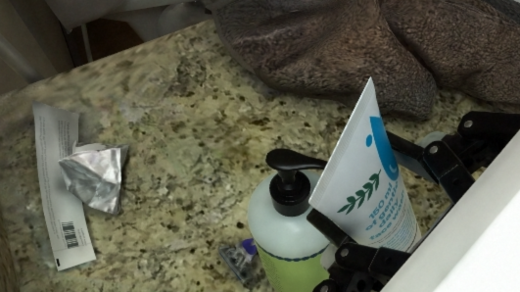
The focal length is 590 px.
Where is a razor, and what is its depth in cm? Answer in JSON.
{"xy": [236, 256], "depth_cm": 50.8}
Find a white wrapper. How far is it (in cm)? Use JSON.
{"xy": [56, 206], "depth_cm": 54.0}
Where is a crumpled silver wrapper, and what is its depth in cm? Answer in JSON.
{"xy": [95, 164], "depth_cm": 53.9}
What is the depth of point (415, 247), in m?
0.245
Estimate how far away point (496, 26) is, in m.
0.517
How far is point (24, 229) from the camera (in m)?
0.541
